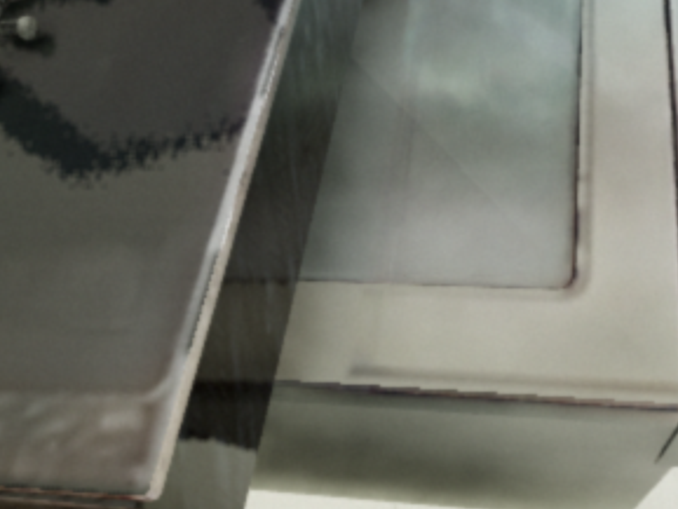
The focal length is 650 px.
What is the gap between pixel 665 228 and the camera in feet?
0.603

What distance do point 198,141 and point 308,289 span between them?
0.245ft

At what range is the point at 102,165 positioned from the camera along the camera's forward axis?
0.165 meters

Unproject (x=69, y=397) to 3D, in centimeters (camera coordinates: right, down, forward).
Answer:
(-4.7, 2.5, 14.2)

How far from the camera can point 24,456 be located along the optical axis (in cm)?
14.0

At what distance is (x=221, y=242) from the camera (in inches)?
5.69

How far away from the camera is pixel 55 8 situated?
0.644ft

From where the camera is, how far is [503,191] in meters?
0.211

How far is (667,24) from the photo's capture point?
8.51 inches

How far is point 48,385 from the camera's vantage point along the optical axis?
0.473 feet

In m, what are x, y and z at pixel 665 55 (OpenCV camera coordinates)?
(0.117, -0.072, 0.207)

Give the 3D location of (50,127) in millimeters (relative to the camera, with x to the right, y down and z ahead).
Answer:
(-66, -32, 176)

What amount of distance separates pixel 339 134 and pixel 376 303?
7.0 cm

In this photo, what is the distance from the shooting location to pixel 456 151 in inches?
8.80
